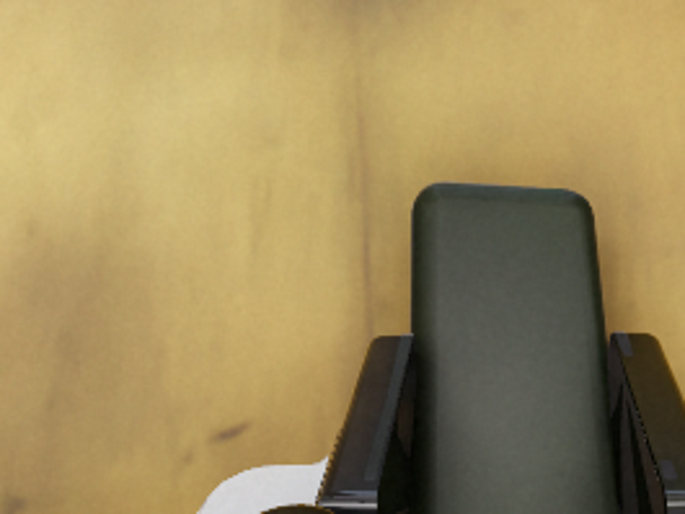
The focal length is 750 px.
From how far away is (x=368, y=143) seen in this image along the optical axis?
0.142 m

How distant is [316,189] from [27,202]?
0.172 ft

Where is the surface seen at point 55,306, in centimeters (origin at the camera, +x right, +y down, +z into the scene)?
(-4.9, 0.9, 14.3)

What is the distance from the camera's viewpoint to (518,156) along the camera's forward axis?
135 millimetres

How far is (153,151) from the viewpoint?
0.489 ft

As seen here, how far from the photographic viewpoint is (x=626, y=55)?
0.450ft

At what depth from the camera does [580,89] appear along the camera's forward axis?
0.137 metres

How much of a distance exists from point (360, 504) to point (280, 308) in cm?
6.7

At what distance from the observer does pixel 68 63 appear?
15.8 cm

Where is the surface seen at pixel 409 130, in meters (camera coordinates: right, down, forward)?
(0.013, -0.023, 0.141)

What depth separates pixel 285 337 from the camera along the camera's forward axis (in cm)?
13.4

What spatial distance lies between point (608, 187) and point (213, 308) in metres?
0.073

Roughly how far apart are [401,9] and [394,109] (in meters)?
0.021

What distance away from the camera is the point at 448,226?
0.111 metres
